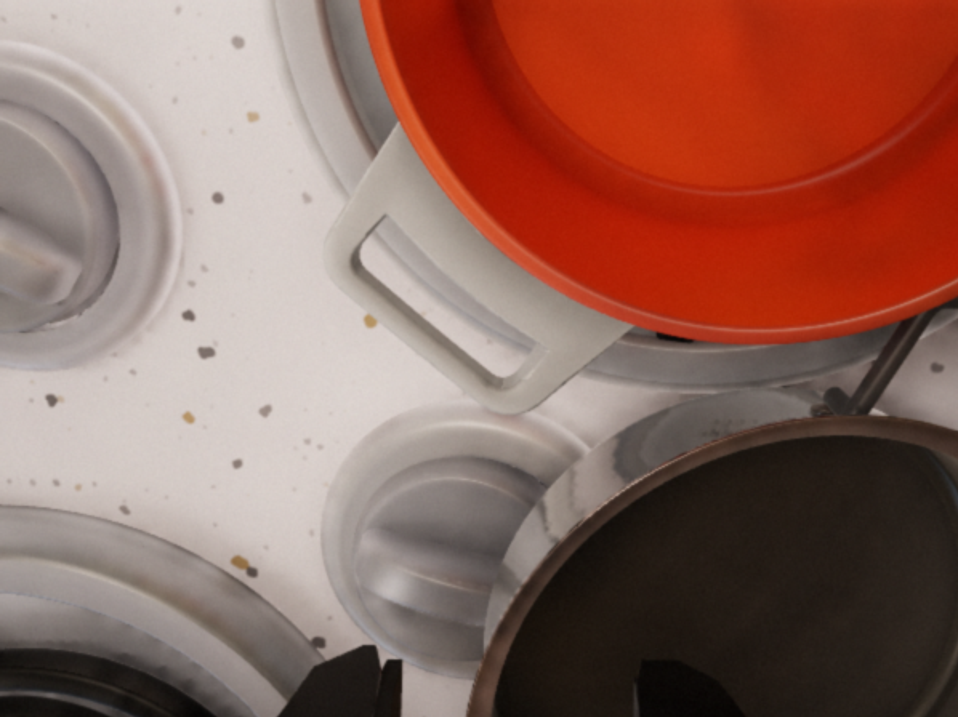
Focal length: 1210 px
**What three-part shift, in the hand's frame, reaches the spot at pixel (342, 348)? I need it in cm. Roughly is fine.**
3 cm left, 4 cm up, 5 cm forward

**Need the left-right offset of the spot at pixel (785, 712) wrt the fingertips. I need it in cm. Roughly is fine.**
5 cm right

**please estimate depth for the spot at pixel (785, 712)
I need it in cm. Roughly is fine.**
Around 21 cm

